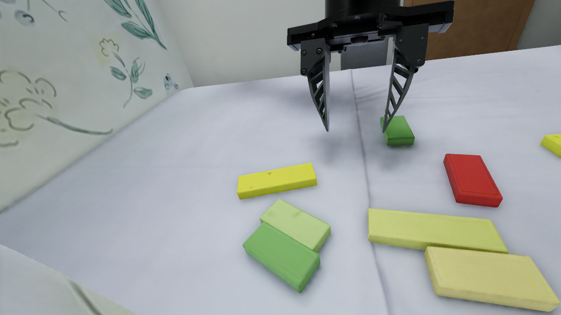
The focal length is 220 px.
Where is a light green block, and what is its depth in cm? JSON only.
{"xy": [299, 223], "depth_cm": 20.1}
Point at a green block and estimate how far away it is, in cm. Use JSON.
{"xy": [300, 266], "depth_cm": 16.9}
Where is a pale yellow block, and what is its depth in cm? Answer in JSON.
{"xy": [446, 263], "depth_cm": 15.3}
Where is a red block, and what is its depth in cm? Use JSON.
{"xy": [467, 187], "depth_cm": 20.1}
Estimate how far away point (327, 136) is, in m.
0.332
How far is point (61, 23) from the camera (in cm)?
39.7
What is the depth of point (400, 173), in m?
0.248
